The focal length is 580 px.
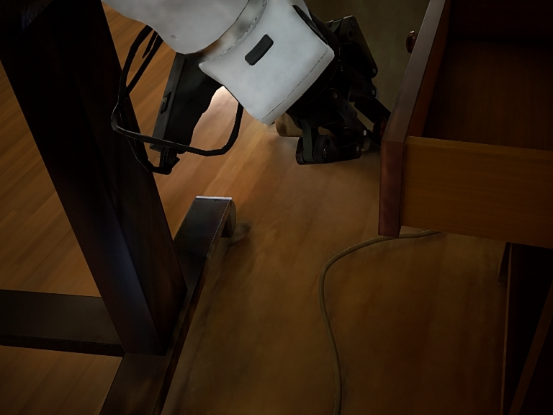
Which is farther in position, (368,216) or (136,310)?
(368,216)

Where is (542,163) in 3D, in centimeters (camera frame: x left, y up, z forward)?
(-19.0, 3.2, 41.2)

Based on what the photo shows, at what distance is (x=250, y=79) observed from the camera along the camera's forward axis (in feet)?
1.185

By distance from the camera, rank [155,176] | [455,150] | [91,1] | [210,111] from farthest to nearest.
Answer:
[210,111] > [155,176] > [91,1] > [455,150]

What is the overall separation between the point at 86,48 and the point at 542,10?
0.513m

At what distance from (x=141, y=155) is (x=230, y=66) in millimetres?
107

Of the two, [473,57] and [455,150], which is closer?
[455,150]

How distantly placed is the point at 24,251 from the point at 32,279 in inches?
3.55

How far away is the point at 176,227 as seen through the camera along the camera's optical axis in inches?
46.49

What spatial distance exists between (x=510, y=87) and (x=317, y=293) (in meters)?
0.512

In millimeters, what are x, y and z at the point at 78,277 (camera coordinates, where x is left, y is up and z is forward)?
(377, -133, 1096)

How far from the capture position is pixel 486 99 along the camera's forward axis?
61.5cm

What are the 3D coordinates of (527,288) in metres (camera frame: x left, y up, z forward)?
(-0.357, -0.115, 0.820)

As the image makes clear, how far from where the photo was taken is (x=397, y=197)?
47.1 cm

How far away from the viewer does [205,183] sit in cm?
128.4

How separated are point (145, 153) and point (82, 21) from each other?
19.8 centimetres

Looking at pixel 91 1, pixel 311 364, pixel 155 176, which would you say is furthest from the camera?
pixel 155 176

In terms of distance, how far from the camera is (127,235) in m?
0.661

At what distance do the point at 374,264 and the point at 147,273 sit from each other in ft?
1.555

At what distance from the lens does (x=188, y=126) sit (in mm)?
448

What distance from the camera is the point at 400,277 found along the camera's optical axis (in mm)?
1027

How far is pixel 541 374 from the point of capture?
0.484 meters

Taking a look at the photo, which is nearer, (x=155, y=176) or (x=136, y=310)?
(x=136, y=310)
